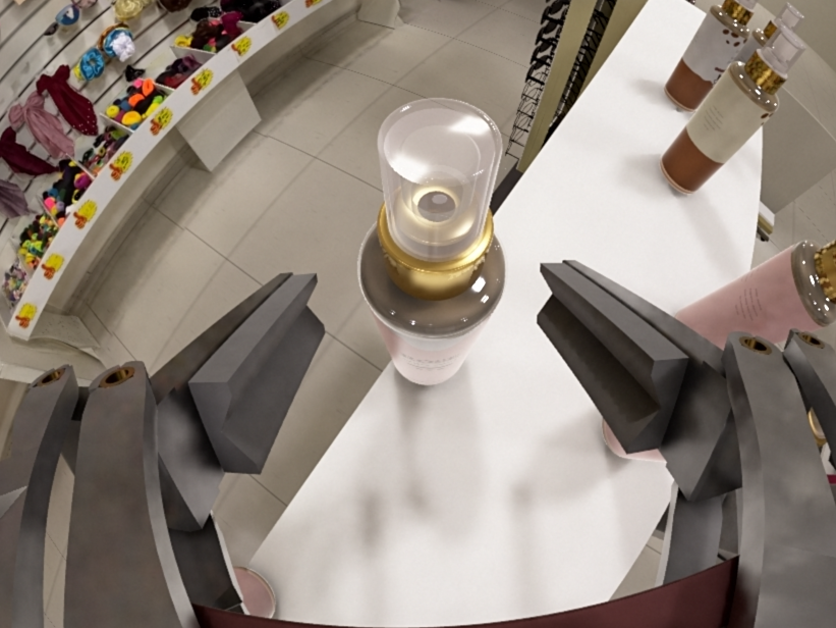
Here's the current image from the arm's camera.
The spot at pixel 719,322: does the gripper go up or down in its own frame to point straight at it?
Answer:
Down.
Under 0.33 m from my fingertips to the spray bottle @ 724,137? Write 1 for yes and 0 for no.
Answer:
1
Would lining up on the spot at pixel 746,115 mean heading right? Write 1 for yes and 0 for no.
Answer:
1
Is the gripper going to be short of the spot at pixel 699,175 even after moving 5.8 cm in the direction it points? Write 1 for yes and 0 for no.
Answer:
1
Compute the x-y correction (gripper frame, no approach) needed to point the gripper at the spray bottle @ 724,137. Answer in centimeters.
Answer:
Right 20.4 cm and up 8.9 cm.
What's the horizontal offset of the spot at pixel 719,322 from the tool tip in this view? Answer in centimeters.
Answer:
Right 16.4 cm.
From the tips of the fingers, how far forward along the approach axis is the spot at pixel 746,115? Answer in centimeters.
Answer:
~7.5 cm.
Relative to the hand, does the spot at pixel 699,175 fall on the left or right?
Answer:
Right.
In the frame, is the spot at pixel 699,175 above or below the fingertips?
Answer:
Above.
